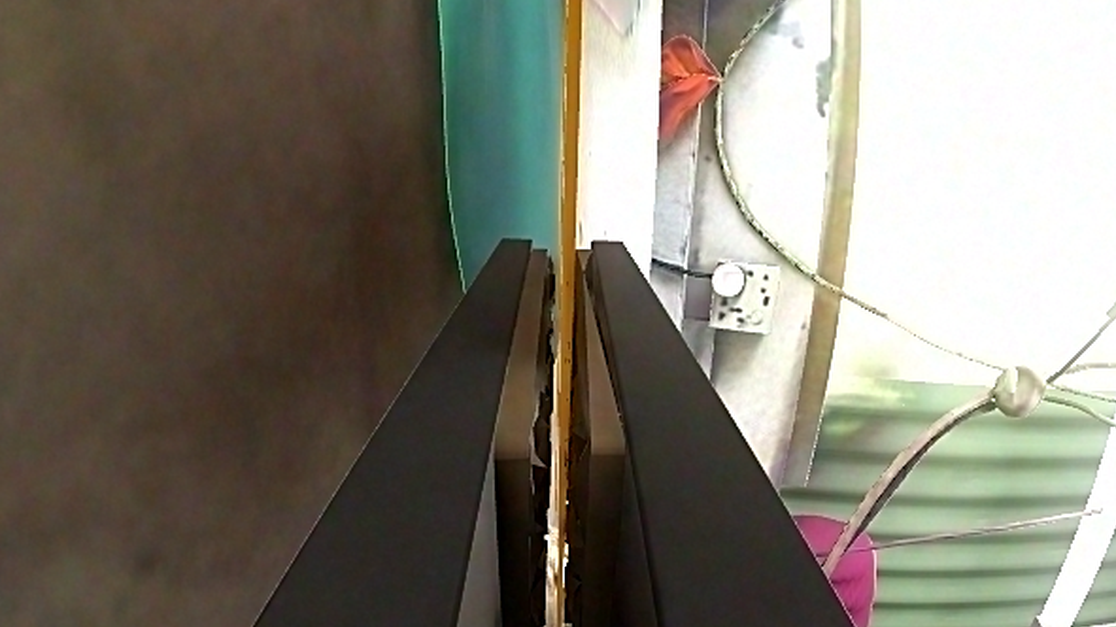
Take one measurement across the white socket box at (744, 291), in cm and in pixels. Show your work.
True size ≈ 9.1 cm
Opposite edges: (740, 330), (749, 261)
Size in pixels = √((749 − 740)² + (330 − 261)²) = 70 px
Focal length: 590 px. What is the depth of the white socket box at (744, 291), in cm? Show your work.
Depth = focal length × true size / size in pixels = 590 × 9.1 / 70 = 76.7 cm
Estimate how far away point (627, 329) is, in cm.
4.7
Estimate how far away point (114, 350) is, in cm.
8.2
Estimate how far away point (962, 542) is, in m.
0.791
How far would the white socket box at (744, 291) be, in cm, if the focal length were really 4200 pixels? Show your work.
Depth = focal length × true size / size in pixels = 4200 × 9.1 / 70 = 546.0 cm
